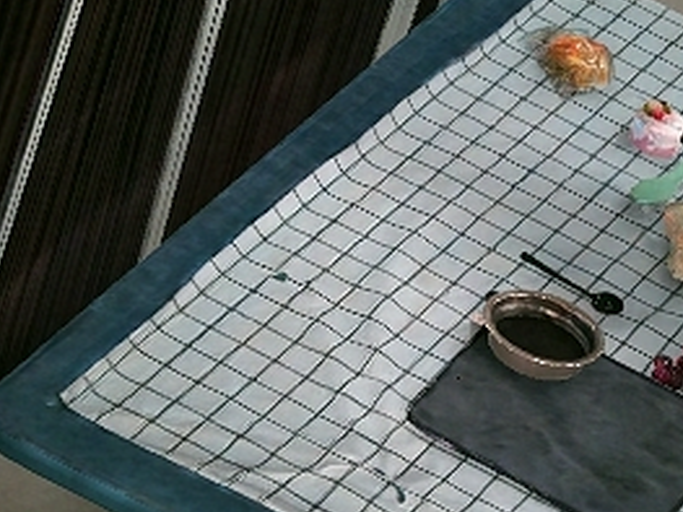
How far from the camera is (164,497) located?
3.520 meters

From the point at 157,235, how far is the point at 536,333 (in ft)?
2.998

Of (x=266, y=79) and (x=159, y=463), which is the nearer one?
(x=159, y=463)

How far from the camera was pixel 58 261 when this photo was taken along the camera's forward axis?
4.428 metres

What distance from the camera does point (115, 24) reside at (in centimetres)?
420.4

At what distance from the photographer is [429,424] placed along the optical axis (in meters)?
3.720

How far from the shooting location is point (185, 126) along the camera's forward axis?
15.061ft

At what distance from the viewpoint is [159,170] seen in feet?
15.079

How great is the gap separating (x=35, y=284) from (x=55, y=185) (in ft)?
0.546

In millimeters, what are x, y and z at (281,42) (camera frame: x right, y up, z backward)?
(-77, 276, -4748)

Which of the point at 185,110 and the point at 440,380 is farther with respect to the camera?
the point at 185,110

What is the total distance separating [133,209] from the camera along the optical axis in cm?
456.4

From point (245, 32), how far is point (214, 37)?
100mm

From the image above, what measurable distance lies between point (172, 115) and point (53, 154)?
36.7cm

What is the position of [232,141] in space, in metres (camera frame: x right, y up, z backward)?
(-0.142, 0.149, -4.771)

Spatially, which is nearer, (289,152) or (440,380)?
(440,380)

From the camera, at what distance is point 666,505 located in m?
3.708
